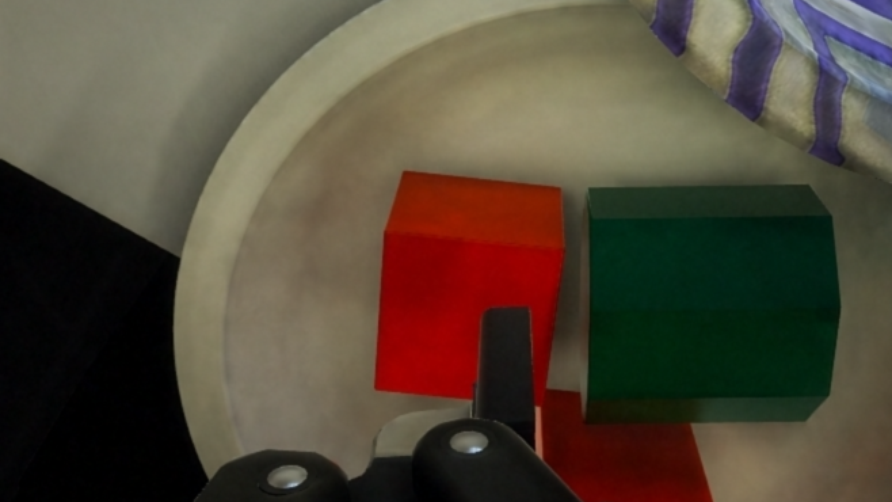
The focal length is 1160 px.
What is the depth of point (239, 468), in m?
0.117
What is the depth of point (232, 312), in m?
0.206
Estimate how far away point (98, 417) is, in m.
0.337
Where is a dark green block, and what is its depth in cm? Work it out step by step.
Pixel: (727, 337)
Edges: (579, 306), (840, 302)
Apparent span = sqrt((840 - 579)**2 + (306 - 302)**2) = 261 px
Physical span ~ 4.1 cm
Depth = focal length * physical span / apparent span = 1160 * 4.1 / 261 = 18.2 cm
